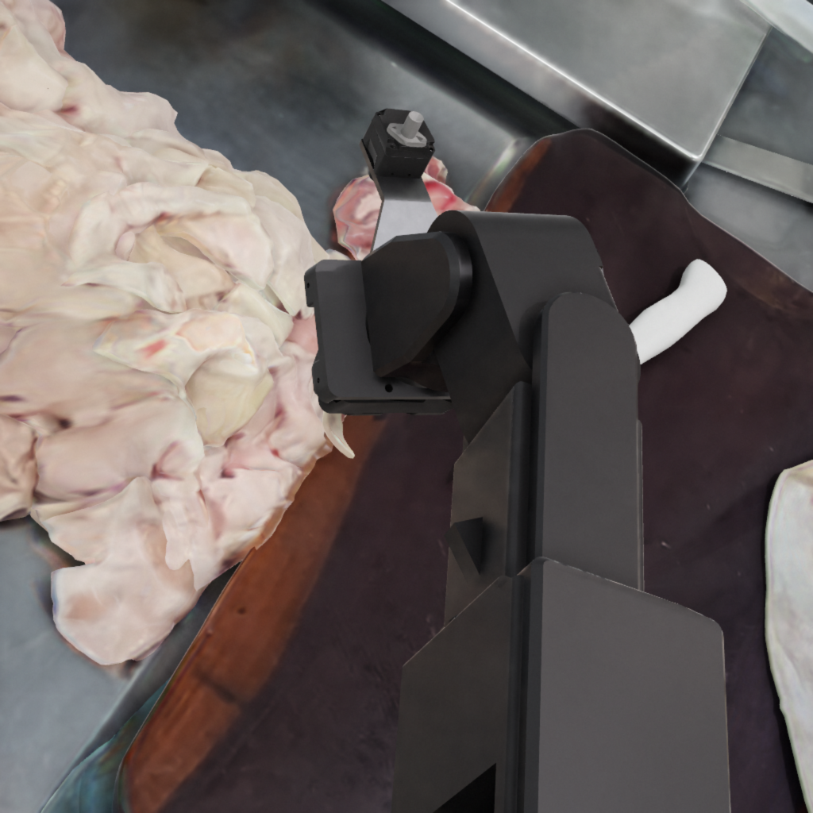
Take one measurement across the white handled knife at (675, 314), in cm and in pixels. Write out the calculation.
Physical size ~ 2.7 cm
Edges: (661, 300), (690, 329)
Size in pixels = sqrt((690 - 661)**2 + (329 - 300)**2) = 41 px
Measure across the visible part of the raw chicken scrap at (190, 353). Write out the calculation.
Physical size ~ 8.8 cm
Edges: (138, 309), (257, 411)
Size in pixels = sqrt((257 - 138)**2 + (411 - 309)**2) = 157 px
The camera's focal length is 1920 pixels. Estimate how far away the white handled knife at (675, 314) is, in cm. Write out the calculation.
Depth = focal length * physical size / size in pixels = 1920 * 2.7 / 41 = 126.4 cm
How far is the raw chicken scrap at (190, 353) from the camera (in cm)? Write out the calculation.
Depth = focal length * physical size / size in pixels = 1920 * 8.8 / 157 = 107.6 cm
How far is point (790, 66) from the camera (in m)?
1.52
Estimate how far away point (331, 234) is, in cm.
125.4
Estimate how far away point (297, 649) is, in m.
1.04
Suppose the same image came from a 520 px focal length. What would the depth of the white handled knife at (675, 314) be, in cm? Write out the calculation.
Depth = focal length * physical size / size in pixels = 520 * 2.7 / 41 = 34.2 cm
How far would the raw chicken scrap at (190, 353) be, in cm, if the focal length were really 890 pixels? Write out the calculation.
Depth = focal length * physical size / size in pixels = 890 * 8.8 / 157 = 49.9 cm
